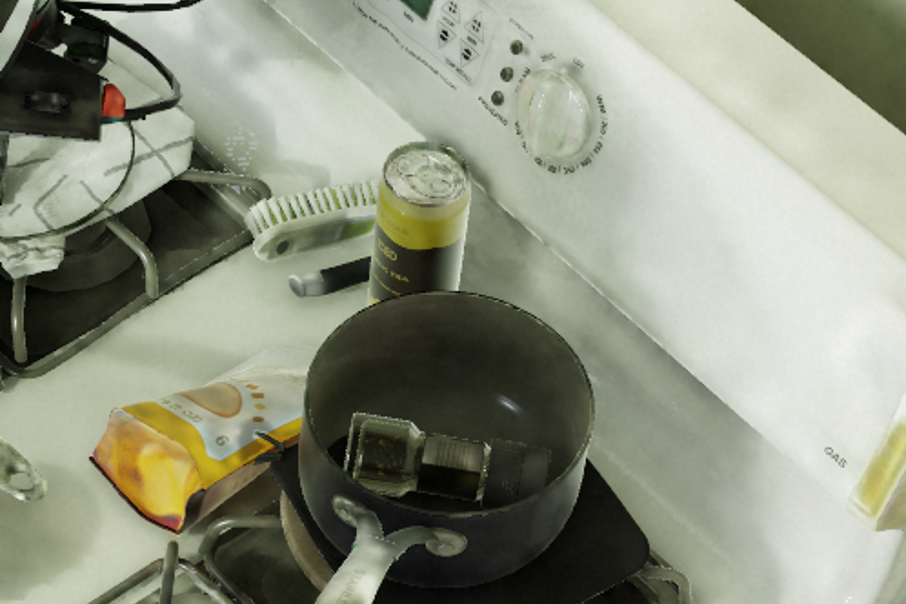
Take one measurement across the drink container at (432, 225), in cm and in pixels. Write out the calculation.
Actual size ≈ 5.5 cm
Edges: (375, 220), (465, 229)
Size in the image = √((465 − 375)² + (229 − 220)²) = 90 px
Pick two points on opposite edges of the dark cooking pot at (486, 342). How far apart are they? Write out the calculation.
Actual size ≈ 14.9 cm
Edges: (303, 497), (563, 527)
Size in the image = √((563 − 303)² + (527 − 497)²) = 262 px
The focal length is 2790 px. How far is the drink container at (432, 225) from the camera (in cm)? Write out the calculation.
Depth = focal length × actual size ÷ size in the image = 2790 × 5.5 ÷ 90 = 170.5 cm
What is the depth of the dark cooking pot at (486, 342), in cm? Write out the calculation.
Depth = focal length × actual size ÷ size in the image = 2790 × 14.9 ÷ 262 = 158.7 cm
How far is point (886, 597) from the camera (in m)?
1.678
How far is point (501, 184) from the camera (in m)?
1.679
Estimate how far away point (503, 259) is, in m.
1.789
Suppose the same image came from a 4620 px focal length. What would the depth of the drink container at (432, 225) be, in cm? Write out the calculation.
Depth = focal length × actual size ÷ size in the image = 4620 × 5.5 ÷ 90 = 282.3 cm
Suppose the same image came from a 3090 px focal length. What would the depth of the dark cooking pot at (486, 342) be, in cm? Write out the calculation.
Depth = focal length × actual size ÷ size in the image = 3090 × 14.9 ÷ 262 = 175.7 cm
